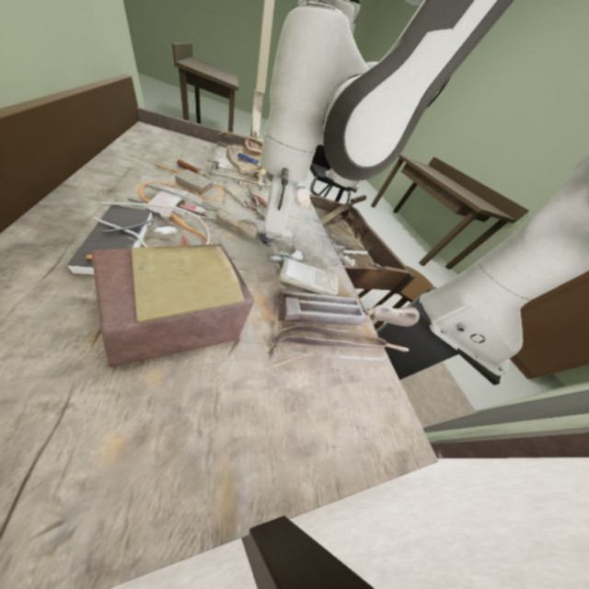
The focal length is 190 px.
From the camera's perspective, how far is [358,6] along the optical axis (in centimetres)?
54.3

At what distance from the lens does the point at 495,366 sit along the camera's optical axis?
0.409 metres

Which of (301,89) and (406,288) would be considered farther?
(406,288)

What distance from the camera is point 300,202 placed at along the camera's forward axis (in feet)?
2.080

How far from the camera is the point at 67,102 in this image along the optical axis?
0.391 meters

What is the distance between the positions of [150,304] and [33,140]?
421 millimetres

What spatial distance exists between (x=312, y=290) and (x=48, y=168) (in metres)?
0.543

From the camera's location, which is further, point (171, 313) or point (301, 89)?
point (301, 89)

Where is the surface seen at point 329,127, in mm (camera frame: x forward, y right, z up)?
(225, 40, 196)

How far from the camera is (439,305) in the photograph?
440 millimetres

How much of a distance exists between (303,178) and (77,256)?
1.205 feet

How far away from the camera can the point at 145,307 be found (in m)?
0.195

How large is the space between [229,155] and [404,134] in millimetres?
655

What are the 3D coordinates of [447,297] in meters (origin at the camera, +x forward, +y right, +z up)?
(0.429, 0.342, -0.007)

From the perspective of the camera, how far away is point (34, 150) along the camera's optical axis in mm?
329

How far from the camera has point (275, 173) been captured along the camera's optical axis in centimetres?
32.1

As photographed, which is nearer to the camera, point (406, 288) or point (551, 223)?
point (551, 223)
